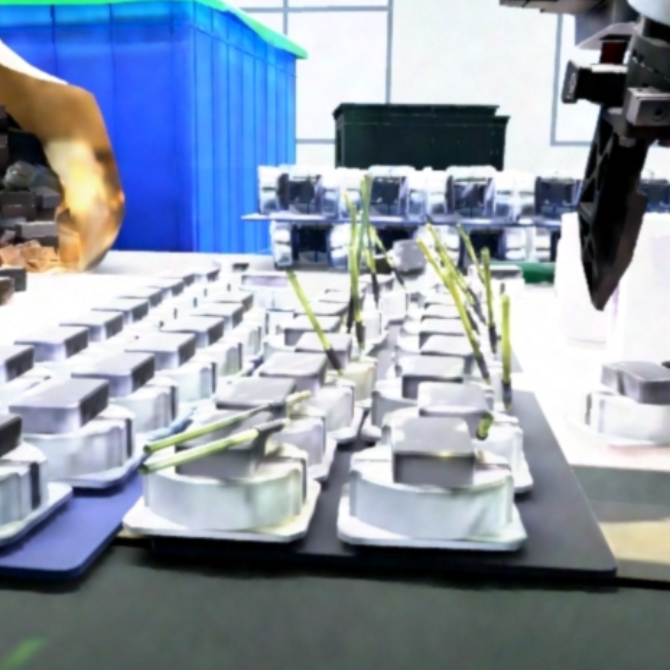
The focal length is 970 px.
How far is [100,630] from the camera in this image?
224mm

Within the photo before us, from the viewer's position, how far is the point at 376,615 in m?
0.235

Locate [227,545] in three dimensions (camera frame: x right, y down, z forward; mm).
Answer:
(-29, 57, 261)

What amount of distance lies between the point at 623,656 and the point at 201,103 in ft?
3.406

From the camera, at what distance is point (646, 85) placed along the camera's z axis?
0.322m

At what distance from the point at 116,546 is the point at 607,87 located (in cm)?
22.3

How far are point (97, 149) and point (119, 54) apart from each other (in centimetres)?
23.3

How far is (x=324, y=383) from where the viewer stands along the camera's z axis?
37.5 cm

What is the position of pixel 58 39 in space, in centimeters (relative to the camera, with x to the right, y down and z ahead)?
(-32.7, -34.9, 114.1)

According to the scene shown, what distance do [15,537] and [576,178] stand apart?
76.2cm

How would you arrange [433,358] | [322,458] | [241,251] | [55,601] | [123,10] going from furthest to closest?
[241,251]
[123,10]
[433,358]
[322,458]
[55,601]

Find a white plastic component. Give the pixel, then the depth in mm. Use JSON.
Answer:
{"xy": [488, 204], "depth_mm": 928}

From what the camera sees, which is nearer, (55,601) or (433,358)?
(55,601)

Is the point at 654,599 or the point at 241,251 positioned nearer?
the point at 654,599

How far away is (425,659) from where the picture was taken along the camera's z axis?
8.45 inches

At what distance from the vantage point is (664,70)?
31.2cm

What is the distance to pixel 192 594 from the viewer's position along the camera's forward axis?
24.4cm

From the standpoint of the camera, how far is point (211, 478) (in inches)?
10.22
